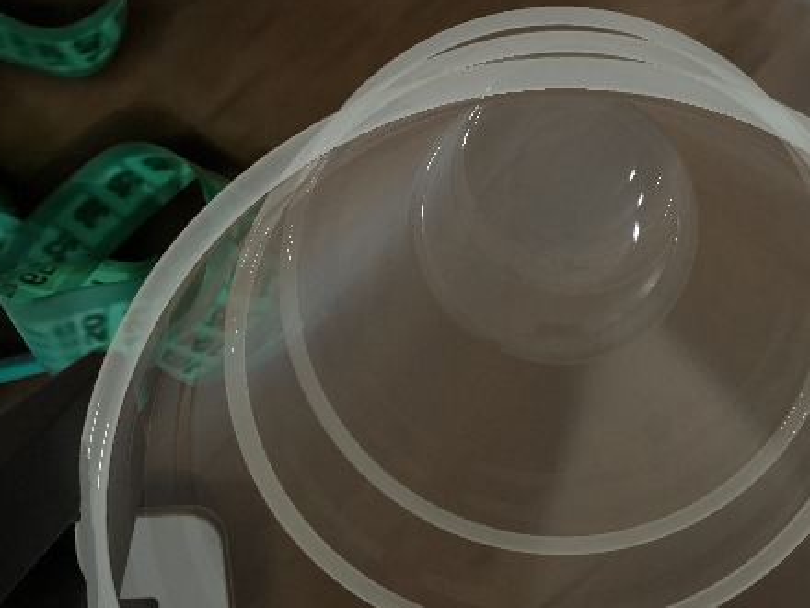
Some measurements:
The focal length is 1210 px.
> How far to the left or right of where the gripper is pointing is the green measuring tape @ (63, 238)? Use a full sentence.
For the fingers to line up with the green measuring tape @ (63, 238), the hand should shift 11.1 centimetres left.
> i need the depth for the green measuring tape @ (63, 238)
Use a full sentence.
The distance between the camera and the green measuring tape @ (63, 238) comes out to 27.3 centimetres.
